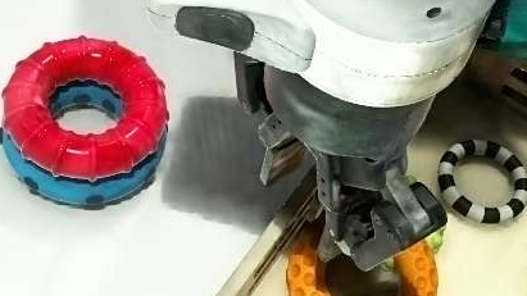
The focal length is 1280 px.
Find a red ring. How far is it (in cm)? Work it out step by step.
Position in the image: (26, 98)
Edge pixels: (21, 153), (148, 64)
Apparent size = sqrt((148 - 21)^2 + (153 - 64)^2) = 155 px
Real size: about 9.1 cm
Distance from the camera = focal length * real size / apparent size = 1280 * 9.1 / 155 = 75.1 cm
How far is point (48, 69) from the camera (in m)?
0.740
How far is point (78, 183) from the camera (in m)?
0.731
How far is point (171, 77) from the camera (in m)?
0.820
